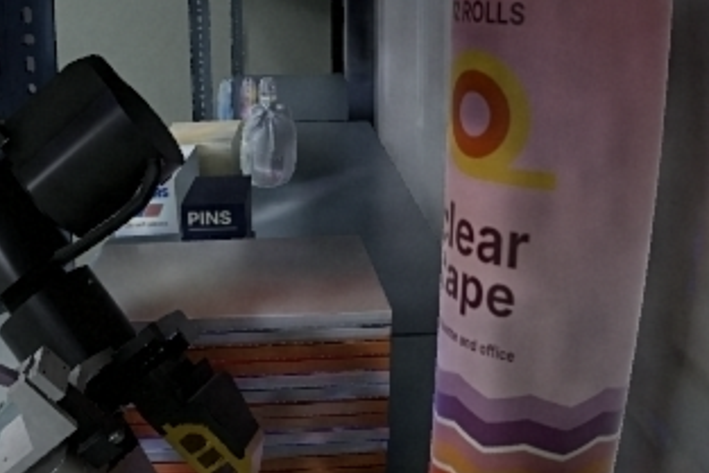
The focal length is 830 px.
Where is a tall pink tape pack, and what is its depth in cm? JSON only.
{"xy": [542, 87], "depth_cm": 29.6}
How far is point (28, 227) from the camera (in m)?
0.376
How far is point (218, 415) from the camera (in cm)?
37.6
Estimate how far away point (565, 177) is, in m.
0.306
